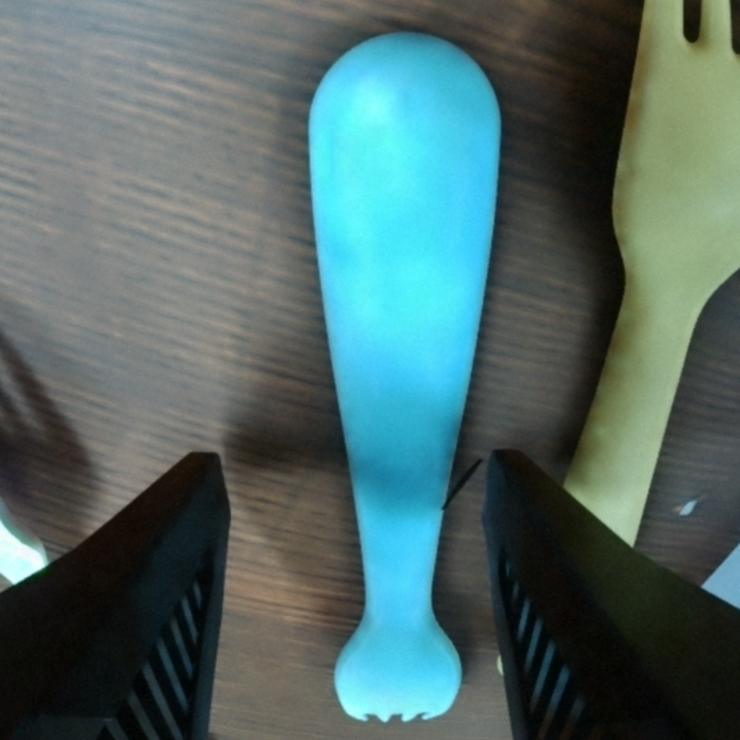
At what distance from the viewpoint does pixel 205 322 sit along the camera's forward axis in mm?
92

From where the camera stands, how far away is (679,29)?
6.0 centimetres

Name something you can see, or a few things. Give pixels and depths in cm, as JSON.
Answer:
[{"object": "light blue fork", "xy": [413, 170], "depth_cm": 7.1}, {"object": "yellow fork", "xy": [722, 107], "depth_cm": 6.3}]

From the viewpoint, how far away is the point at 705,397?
0.102 m

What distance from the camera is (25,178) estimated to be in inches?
3.11

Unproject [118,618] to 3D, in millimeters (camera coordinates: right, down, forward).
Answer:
(-22, 23, 56)

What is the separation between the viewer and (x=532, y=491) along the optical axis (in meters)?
0.082

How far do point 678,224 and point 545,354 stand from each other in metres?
0.030

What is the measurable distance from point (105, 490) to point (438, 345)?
66 mm

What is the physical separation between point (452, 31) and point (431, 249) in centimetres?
2.6

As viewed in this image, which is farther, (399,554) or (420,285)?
(399,554)

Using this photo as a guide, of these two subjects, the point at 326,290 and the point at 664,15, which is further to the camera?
the point at 326,290

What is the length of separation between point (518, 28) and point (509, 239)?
0.090 ft

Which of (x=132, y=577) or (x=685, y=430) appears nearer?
(x=132, y=577)

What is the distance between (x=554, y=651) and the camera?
6.9cm

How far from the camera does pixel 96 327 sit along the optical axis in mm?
92

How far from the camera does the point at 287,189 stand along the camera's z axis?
0.081 meters

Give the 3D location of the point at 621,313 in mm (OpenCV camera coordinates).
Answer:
(35, -7, 89)
